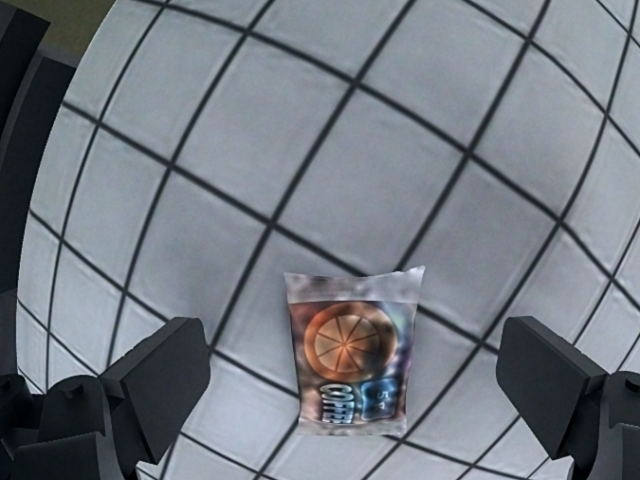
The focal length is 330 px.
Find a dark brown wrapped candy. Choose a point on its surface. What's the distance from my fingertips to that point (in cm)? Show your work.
Where the fingertips would meet: pixel (354, 344), depth: about 9.2 cm
Dark brown wrapped candy: pixel (367, 315), depth: about 9.2 cm
Ahead = object depth - fingertip depth = 9.2 - 9.2 = 0.0 cm
Right of the fingertips: about 0.4 cm
Down from the fingertips: about -0.8 cm
Distance = sqrt(ahead^2 + right^2 + down^2) = sqrt(0.0^2 + 0.4^2 + (-0.8)^2) = 0.9 cm
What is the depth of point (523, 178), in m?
0.088
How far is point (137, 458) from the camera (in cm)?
4.7
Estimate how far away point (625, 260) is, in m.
0.093
